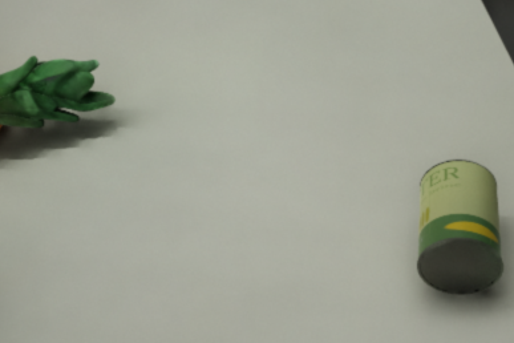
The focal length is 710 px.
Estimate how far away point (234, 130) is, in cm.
51.7
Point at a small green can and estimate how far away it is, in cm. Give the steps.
Position in the image: (462, 202)
Opposite edges: (460, 159), (460, 295)
Size in pixels = 295 - 159 = 136 px
True size: about 7.4 cm
Distance from the camera = focal length * true size / size in pixels = 710 * 7.4 / 136 = 38.6 cm
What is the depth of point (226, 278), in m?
0.414
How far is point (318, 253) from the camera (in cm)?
41.9
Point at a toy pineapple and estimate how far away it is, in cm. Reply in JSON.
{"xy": [12, 92], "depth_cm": 51.3}
